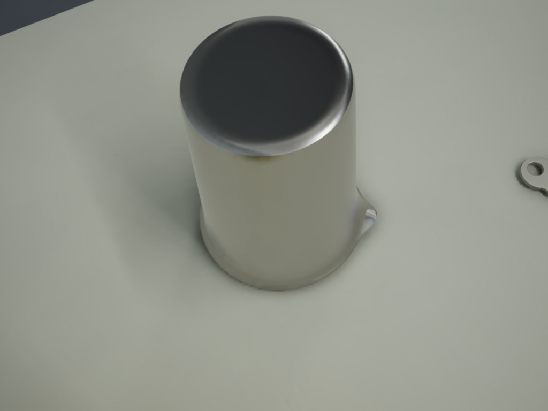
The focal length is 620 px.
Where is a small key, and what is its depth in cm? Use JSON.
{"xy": [541, 162], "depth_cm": 23.0}
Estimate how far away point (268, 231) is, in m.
0.182
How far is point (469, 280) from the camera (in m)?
0.215
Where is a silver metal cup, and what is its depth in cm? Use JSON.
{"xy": [298, 203], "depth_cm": 17.0}
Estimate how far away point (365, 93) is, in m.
0.252
